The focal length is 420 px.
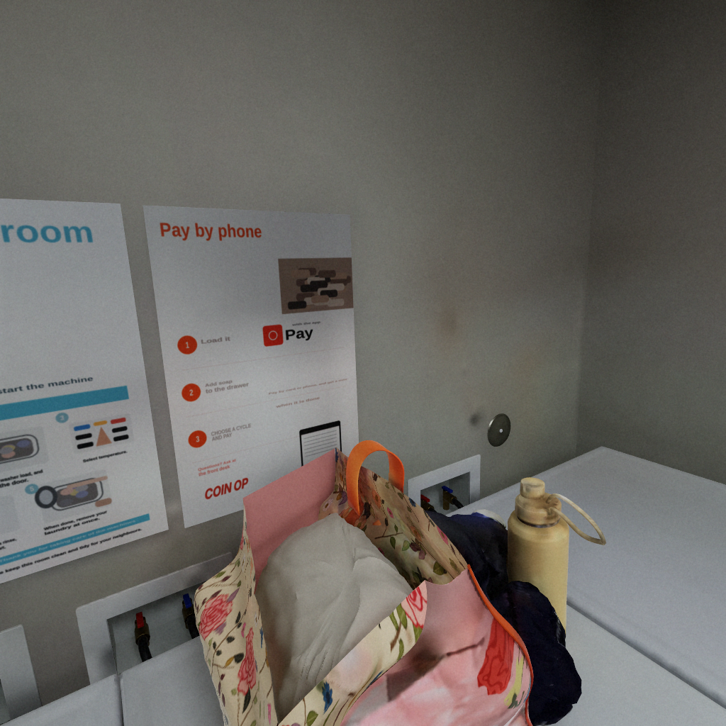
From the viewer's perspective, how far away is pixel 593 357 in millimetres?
1457

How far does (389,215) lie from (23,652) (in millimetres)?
1079

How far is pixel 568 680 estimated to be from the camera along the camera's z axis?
0.517 meters

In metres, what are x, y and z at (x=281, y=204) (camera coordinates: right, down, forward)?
(-0.162, -0.316, 0.842)

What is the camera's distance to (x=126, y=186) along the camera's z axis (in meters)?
0.700

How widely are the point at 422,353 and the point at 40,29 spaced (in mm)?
911

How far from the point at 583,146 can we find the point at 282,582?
147.4cm

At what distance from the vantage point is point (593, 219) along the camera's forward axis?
1.392 meters

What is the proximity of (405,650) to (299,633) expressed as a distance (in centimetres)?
14.8

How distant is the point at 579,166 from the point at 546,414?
2.618 ft

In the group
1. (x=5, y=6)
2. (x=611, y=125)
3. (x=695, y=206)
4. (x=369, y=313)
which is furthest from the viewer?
(x=611, y=125)

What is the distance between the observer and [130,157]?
696 mm

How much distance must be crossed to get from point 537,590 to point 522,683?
27.0 centimetres

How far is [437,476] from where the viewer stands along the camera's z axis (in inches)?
46.62

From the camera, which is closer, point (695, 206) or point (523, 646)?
point (523, 646)

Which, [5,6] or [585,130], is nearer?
[5,6]

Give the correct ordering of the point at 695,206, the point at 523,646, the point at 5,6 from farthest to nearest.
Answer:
the point at 695,206, the point at 5,6, the point at 523,646

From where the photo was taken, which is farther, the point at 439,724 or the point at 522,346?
the point at 522,346

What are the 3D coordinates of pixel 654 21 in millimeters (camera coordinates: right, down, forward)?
(814, -955, 1182)

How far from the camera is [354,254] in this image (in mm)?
947

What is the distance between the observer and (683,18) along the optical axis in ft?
3.703

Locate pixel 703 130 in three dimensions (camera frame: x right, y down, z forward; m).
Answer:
(0.908, -0.621, 1.127)

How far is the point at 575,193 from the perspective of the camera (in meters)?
1.336
